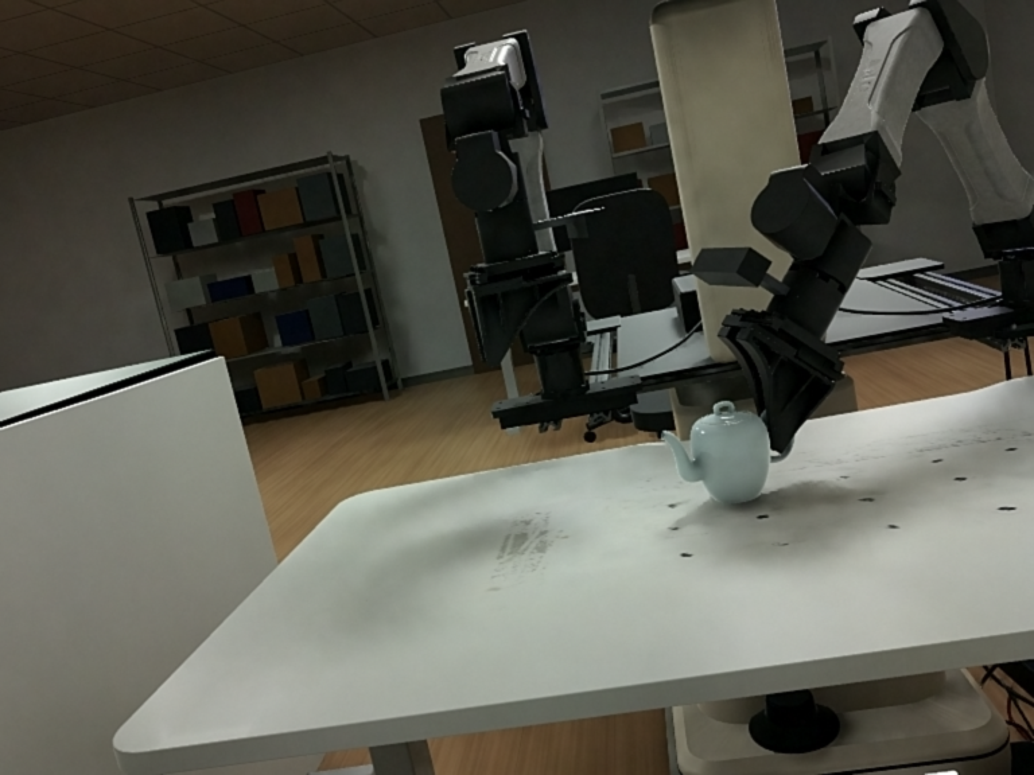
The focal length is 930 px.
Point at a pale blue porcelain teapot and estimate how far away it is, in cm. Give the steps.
Location: (731, 475)
Opposite edges: (723, 423), (751, 500)
Size in pixels = sqrt((751 - 723)^2 + (500 - 423)^2) = 82 px
Physical size: about 7.6 cm
Distance = focal length * physical size / size in pixels = 930 * 7.6 / 82 = 86.2 cm
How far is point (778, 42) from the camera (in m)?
1.237
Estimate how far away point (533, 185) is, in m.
1.157
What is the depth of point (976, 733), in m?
1.375
